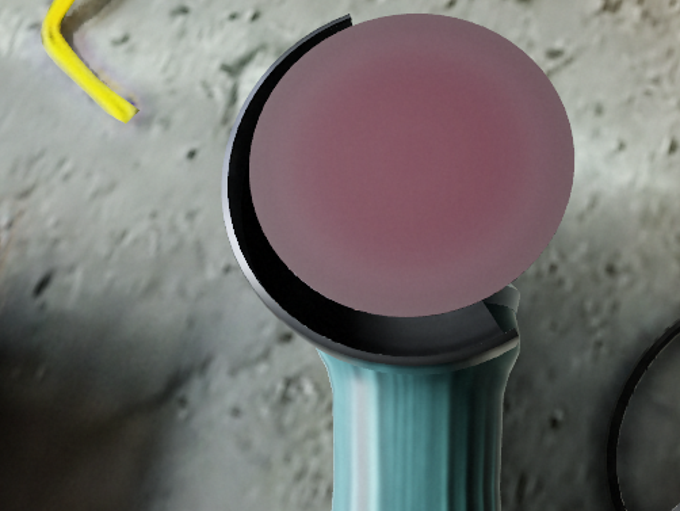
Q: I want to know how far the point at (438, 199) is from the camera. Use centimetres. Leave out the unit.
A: 19.9
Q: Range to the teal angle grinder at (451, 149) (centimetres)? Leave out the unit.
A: 20.2
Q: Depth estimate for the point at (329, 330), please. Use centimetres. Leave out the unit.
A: 22.8
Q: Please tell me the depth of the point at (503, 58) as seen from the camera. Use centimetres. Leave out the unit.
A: 20.7
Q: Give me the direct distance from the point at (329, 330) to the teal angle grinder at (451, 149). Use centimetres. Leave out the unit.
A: 6.7
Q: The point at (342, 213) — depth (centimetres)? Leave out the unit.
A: 20.2
